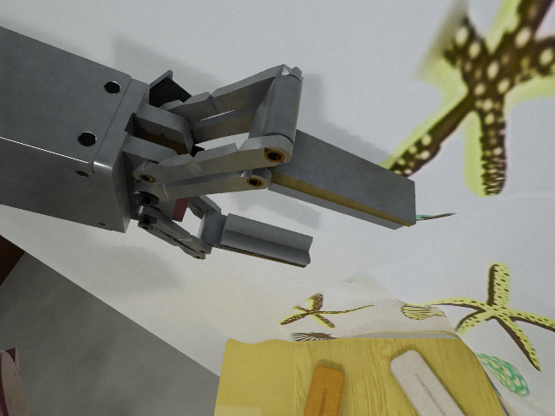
Find the depth of the light grey glasses case at pixel (427, 386).
Options: 0.60 meters | 1.32 meters
=> 0.60 meters
What is the distance between the camera and the point at (113, 178)?
Options: 0.21 meters | 0.38 meters | 0.11 meters | 0.72 meters
=> 0.11 meters
How far does the orange glasses case at pixel (321, 386) lie from the point of view of this shot?
Options: 0.65 meters | 1.06 meters | 1.74 meters
=> 0.65 meters
Say how far the light grey glasses case at pixel (427, 386) is from the orange glasses case at pixel (321, 386).
Options: 0.21 meters | 0.14 meters
=> 0.21 meters
What is the direct line distance between the point at (234, 190) and the point at (210, 404)?
Options: 4.11 meters | 6.59 meters | 1.60 meters | 2.56 meters
=> 1.60 meters
Estimate the true distance between the point at (109, 347) and the point at (340, 408).
Options: 1.56 meters | 1.05 meters | 0.47 meters | 0.70 meters
=> 1.56 meters
How far is the point at (340, 408) from where the picture was taken?
Options: 0.64 meters | 0.23 meters | 0.45 meters | 0.32 meters
=> 0.64 meters
Which is further into the scene, the point at (287, 133) or the point at (210, 404)?
Options: the point at (287, 133) | the point at (210, 404)
=> the point at (210, 404)
